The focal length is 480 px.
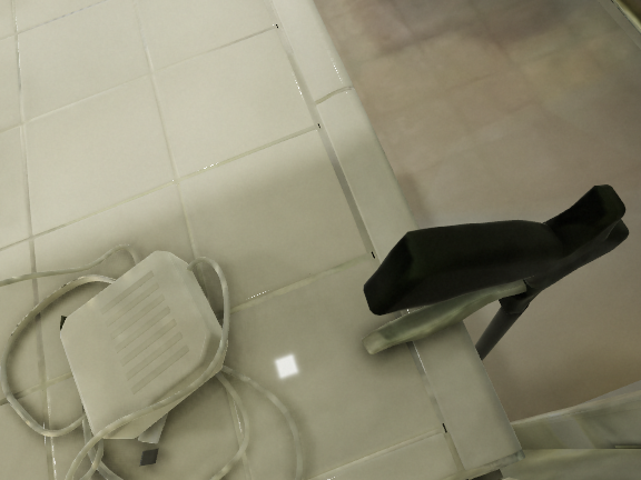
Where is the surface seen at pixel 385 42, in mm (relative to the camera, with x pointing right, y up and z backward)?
(216, 650, -1576)

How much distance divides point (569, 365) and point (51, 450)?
109.9 cm

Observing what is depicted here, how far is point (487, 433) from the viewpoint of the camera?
0.813ft

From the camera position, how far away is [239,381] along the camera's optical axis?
0.285 m

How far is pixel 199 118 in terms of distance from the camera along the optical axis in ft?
1.217

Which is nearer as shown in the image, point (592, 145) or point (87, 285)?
point (87, 285)

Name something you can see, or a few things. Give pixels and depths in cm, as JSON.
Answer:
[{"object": "white adapter box", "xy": [165, 312], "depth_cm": 27.1}]

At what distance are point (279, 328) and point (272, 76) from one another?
0.200m

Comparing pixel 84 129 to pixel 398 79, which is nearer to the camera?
pixel 84 129

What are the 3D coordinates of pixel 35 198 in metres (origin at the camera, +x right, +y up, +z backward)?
(-0.212, 0.031, -0.366)

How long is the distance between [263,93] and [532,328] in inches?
39.36

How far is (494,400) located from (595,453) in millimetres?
67

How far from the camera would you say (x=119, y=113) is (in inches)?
15.23

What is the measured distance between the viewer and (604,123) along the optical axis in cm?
132.2

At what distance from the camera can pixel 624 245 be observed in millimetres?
1178

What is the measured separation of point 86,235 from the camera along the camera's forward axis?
1.132ft

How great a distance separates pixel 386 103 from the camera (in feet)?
4.842
